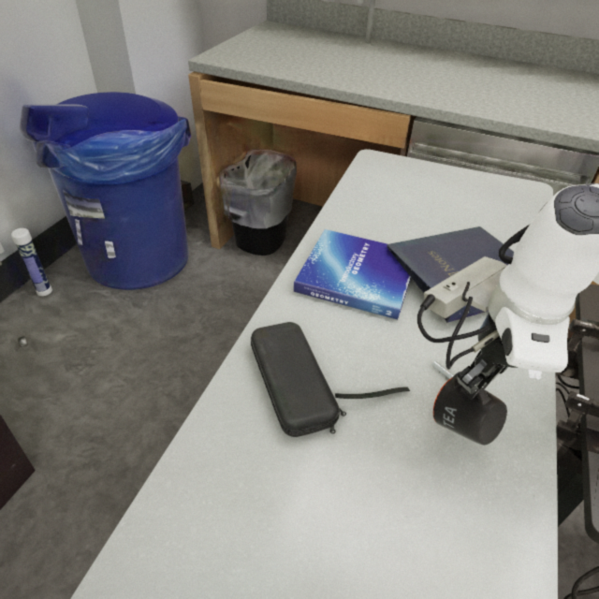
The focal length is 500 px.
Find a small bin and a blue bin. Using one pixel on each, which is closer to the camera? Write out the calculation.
Small bin: pixel (247, 180), depth: about 235.1 cm
Blue bin: pixel (86, 164), depth: about 173.0 cm
Compare the depths: 173.0 < 235.1
Closer to the camera: blue bin
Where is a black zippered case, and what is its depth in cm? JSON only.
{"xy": [294, 367], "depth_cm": 89.4}
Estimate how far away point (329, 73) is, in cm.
179.2
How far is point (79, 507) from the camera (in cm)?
148.1
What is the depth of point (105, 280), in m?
2.164
